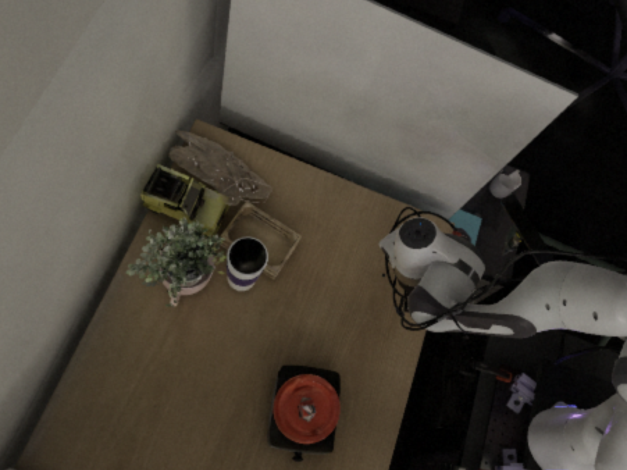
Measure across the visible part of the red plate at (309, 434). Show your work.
Actual size: about 13.9 cm
Opposite edges: (307, 374), (307, 443)
Size in the image = 443 - 374 = 69 px
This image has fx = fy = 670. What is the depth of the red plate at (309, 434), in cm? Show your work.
Depth = focal length * actual size / size in the image = 670 * 13.9 / 69 = 135.0 cm
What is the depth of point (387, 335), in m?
1.626
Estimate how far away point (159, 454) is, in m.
1.413
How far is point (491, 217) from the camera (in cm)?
207.6
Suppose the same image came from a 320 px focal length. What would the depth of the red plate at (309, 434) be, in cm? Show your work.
Depth = focal length * actual size / size in the image = 320 * 13.9 / 69 = 64.5 cm
